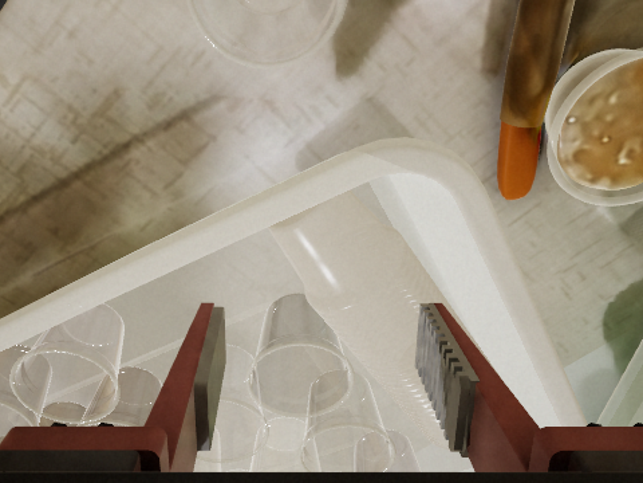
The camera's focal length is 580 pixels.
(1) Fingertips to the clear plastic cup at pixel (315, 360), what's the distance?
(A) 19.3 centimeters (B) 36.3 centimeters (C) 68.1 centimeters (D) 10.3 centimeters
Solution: D
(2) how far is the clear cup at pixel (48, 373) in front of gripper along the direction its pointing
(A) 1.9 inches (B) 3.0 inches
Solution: B
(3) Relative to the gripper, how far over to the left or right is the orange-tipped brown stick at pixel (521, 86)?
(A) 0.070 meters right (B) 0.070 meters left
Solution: A
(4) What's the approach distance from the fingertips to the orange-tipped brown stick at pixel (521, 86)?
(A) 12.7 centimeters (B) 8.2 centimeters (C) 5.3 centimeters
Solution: C
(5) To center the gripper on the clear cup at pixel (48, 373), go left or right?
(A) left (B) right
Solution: A
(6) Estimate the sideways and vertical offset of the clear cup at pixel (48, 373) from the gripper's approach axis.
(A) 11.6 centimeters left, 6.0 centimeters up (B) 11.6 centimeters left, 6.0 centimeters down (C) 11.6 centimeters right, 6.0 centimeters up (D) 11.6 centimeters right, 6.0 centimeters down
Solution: B
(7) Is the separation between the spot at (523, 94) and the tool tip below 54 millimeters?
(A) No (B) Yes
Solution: A
